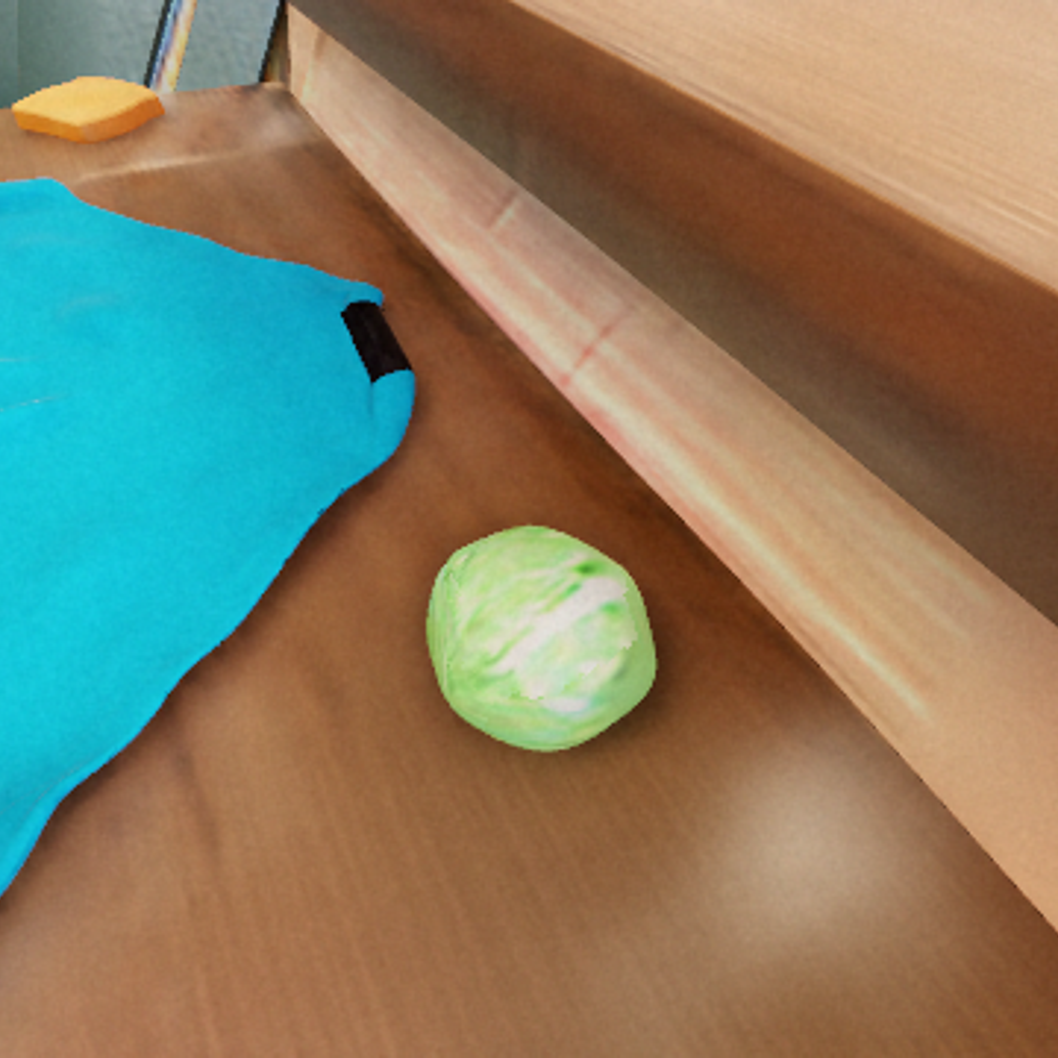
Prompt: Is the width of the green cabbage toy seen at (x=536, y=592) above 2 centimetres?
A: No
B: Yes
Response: B

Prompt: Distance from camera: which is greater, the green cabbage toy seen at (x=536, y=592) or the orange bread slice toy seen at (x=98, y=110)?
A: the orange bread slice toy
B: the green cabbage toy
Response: A

